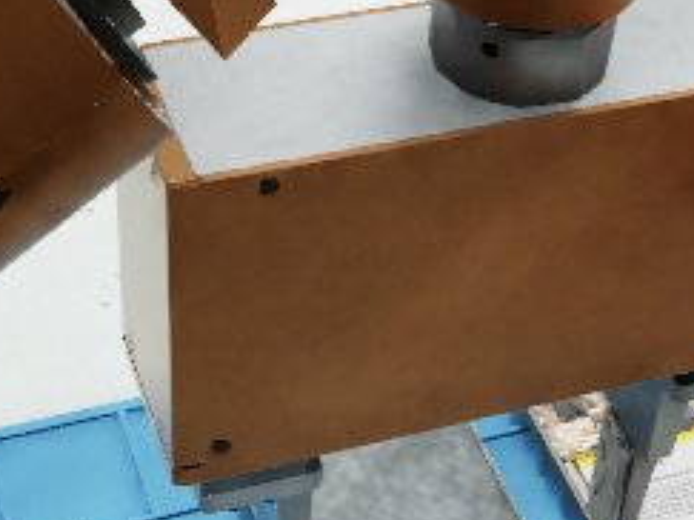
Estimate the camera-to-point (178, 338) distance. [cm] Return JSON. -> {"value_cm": 36.1}
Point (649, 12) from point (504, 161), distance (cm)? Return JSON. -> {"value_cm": 5.2}
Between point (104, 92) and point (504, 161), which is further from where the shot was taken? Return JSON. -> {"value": "point (504, 161)"}
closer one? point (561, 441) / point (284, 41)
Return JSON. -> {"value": "point (284, 41)"}
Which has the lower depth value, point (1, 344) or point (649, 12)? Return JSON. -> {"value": "point (649, 12)"}
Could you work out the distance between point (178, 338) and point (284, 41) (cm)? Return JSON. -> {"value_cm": 6.2}
